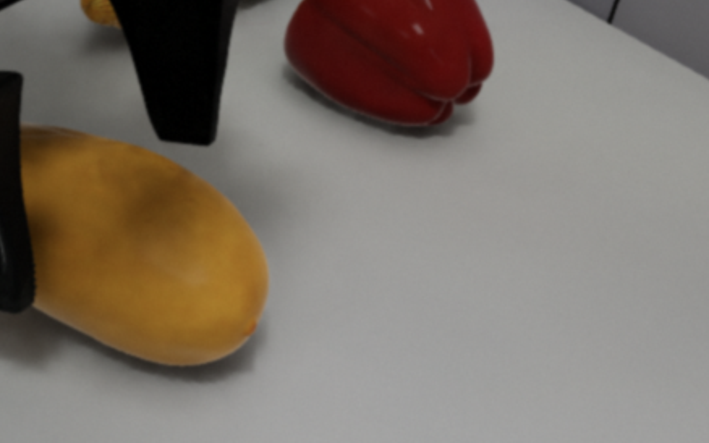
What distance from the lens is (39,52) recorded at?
462 mm

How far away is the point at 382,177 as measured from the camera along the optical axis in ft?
1.387

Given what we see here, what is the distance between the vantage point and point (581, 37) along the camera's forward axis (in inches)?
23.69

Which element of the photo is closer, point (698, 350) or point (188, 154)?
point (698, 350)

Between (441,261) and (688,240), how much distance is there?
0.120 metres

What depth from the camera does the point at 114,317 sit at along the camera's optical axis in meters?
0.277

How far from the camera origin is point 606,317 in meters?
0.366

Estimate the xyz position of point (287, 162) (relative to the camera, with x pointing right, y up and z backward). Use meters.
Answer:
(-0.029, 0.025, -0.419)

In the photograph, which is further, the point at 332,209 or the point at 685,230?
the point at 685,230

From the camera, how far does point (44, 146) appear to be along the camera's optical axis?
0.952ft

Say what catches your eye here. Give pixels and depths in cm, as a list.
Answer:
- yellow mango [120, 269]: 27.1 cm
- red bell pepper [387, 16]: 42.7 cm

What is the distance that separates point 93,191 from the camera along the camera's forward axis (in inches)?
11.00

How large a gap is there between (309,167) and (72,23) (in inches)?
6.46

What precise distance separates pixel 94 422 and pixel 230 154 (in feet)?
0.539

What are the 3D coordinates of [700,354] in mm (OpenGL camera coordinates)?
(125, -49, -358)

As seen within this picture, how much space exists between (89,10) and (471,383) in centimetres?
25.5

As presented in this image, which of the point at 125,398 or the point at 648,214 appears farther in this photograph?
the point at 648,214

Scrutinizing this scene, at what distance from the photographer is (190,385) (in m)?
0.298
